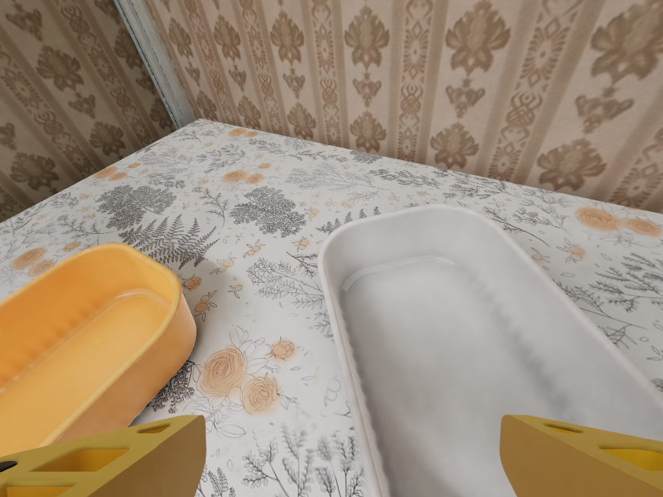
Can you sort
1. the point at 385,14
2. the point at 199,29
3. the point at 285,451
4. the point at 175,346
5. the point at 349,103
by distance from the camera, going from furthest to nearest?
the point at 199,29 → the point at 349,103 → the point at 385,14 → the point at 175,346 → the point at 285,451

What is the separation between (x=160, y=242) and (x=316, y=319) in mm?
253

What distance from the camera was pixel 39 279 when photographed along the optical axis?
262 mm

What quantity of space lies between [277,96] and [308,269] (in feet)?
1.238

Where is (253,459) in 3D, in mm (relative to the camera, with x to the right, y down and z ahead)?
(-58, 152, 214)

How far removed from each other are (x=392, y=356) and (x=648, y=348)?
0.663ft

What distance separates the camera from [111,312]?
30.9cm

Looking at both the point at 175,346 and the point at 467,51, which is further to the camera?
the point at 467,51

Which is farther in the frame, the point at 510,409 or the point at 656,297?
the point at 656,297

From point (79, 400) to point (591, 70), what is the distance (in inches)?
22.95

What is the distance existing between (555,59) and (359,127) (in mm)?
262

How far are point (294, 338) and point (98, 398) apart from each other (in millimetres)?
146

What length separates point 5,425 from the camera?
24.0cm

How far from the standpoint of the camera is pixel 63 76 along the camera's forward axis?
19.56 inches

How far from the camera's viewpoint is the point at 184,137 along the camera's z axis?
611 millimetres

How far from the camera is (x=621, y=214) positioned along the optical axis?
0.340m

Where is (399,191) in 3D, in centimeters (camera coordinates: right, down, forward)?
(9.5, -8.2, 40.8)

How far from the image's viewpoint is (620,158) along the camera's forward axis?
334mm

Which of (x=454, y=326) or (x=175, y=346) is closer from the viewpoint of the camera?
(x=175, y=346)

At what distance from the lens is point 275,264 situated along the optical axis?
0.338 m

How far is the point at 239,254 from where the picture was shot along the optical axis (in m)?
0.353

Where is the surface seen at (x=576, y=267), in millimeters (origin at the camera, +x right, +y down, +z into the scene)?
(245, 18, 298)

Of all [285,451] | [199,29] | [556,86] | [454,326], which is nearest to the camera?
[285,451]
